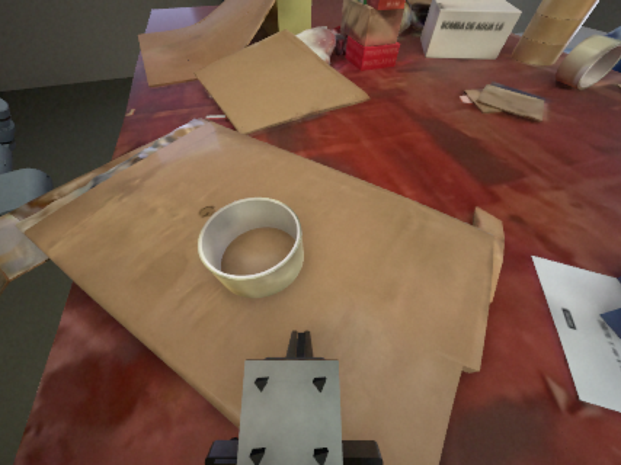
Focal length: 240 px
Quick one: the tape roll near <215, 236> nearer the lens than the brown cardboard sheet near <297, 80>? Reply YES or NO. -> YES
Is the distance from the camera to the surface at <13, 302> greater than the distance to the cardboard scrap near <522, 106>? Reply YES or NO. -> YES
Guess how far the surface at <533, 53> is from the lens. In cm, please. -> 64.8 centimeters
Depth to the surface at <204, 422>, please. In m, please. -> 0.184 meters
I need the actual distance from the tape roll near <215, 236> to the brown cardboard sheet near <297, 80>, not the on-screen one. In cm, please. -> 44.3 centimeters
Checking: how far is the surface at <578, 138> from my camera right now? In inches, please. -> 17.3 inches
